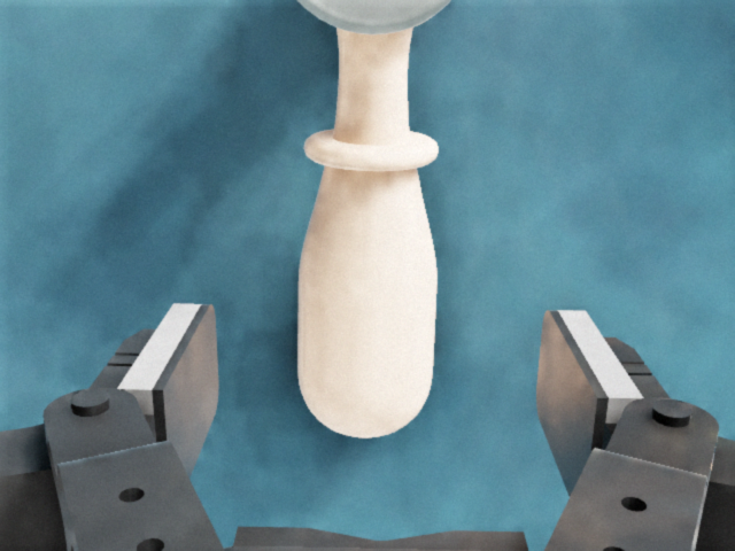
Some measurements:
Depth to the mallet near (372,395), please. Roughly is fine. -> Maybe 17 cm.
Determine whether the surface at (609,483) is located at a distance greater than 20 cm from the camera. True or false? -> false
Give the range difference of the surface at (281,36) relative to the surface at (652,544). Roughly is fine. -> Around 12 cm deeper.
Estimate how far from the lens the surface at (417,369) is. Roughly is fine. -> It's about 17 cm away.
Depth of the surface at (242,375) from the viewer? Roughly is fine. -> Depth: 20 cm.
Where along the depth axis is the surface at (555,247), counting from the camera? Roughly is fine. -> Somewhere near 20 cm.
